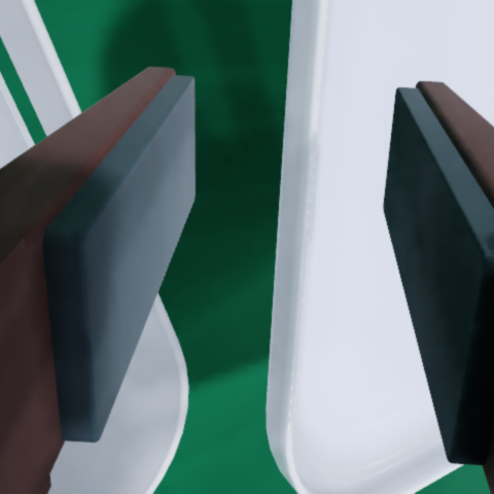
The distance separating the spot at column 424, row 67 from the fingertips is 0.070 m.
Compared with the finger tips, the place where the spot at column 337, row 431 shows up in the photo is lower.
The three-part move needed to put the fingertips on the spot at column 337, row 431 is 0.012 m to the right, 0.096 m down and 0.053 m forward.
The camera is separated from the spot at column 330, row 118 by 0.154 m.
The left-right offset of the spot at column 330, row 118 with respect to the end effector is 0.007 m to the right.
